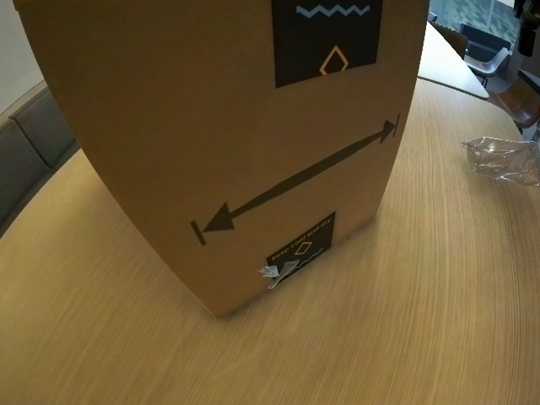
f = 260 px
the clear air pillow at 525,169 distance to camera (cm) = 23.6
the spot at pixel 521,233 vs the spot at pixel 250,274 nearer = spot at pixel 250,274
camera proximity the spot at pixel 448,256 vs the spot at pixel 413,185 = spot at pixel 448,256
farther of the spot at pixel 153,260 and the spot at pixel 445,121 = spot at pixel 445,121
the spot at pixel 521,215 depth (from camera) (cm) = 25.9
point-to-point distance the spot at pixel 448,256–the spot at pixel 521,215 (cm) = 18.1
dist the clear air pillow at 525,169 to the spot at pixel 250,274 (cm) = 38.8
